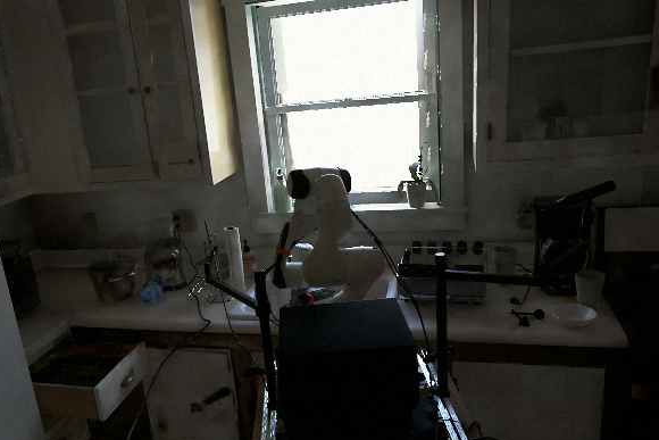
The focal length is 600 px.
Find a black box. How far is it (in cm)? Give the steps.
Pixel: (366, 343)
Edge pixels: (277, 360), (416, 350)
Size in pixels = sqrt((416 - 277)^2 + (360 - 350)^2) = 139 px
Physical size ≈ 30.9 cm
Distance = focal length * physical size / size in pixels = 600 * 30.9 / 139 = 133.4 cm
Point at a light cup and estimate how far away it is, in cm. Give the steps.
Pixel: (590, 297)
Edge pixels: (583, 305), (591, 270)
Size in pixels = sqrt((591 - 583)^2 + (305 - 270)^2) = 36 px
Physical size ≈ 12.6 cm
Distance = focal length * physical size / size in pixels = 600 * 12.6 / 36 = 210.0 cm
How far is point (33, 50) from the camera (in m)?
2.443
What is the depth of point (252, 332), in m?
2.193
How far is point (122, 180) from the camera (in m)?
2.507
